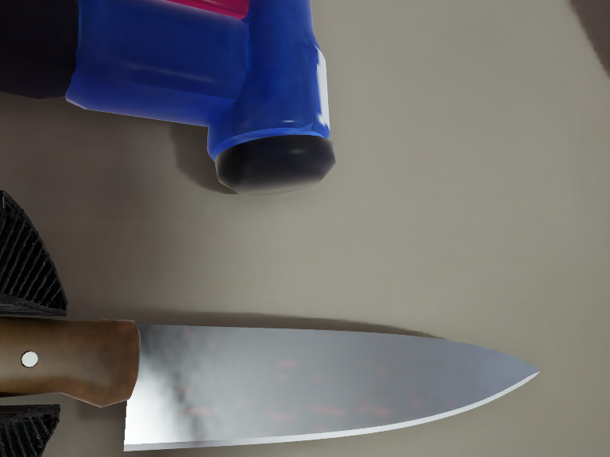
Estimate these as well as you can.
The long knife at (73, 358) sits 18.3 cm from the camera.
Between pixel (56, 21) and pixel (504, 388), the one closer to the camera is pixel (56, 21).
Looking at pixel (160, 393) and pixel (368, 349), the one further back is pixel (368, 349).
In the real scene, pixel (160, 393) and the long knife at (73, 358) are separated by 3.1 cm, point to point.
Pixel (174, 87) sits 21.6 cm from the camera.
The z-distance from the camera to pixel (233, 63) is 22.7 cm.
